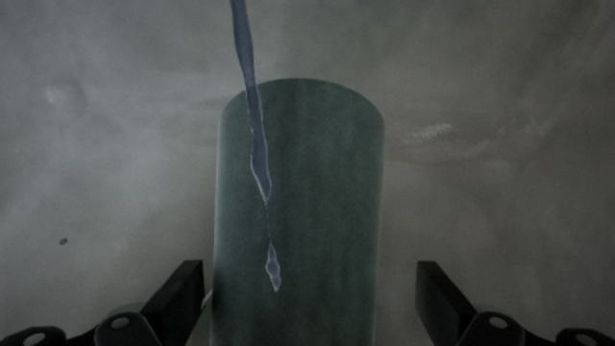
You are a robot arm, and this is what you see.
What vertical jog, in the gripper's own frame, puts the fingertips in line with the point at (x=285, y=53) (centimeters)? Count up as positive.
10.7

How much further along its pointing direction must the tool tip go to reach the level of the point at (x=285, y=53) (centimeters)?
9.3

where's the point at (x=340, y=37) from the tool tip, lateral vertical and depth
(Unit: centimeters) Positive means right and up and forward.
(2.1, 11.5, 8.3)

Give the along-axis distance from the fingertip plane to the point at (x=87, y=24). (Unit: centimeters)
10.2

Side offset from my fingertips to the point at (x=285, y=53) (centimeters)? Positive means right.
-1.5

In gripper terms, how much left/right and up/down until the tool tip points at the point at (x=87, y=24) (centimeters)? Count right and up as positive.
(-15.0, 12.8)

